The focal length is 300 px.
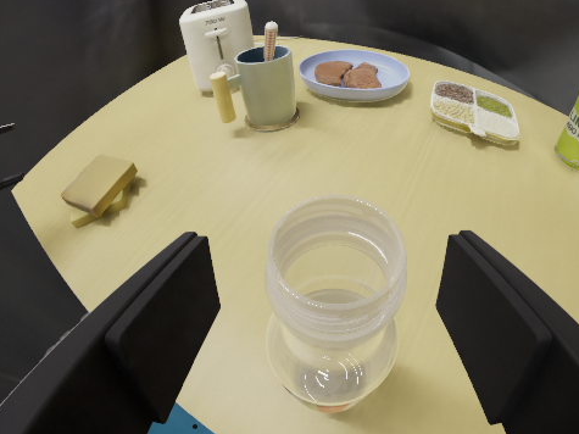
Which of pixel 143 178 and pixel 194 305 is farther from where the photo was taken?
pixel 143 178

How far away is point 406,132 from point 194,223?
325 mm

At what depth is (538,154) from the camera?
1.211ft

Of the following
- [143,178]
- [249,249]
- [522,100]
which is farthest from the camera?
[522,100]

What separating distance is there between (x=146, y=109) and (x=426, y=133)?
21.53 inches

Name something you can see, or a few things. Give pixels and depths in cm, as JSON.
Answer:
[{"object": "white divided tray", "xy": [463, 110], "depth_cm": 41.8}, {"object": "toast slice", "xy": [118, 202], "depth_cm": 36.3}, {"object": "clear bottle", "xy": [323, 241], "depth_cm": 9.0}, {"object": "grey-green mug", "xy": [256, 88], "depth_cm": 39.3}]

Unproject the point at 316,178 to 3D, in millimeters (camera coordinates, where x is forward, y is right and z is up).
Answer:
(366, 33, 47)

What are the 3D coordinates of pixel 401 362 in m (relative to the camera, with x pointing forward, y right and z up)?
(0.217, 0.093, -0.121)

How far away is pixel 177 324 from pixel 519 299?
6.4 cm

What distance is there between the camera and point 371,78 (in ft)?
1.631

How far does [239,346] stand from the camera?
24.3 cm

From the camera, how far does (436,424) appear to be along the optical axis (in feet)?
0.581

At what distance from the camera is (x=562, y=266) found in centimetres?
24.3

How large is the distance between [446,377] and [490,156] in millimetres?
328

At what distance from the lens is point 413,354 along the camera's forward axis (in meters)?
0.220

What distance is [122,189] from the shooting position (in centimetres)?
37.4

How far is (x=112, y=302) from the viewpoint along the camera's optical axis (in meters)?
0.044

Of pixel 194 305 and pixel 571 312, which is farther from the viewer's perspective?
pixel 571 312
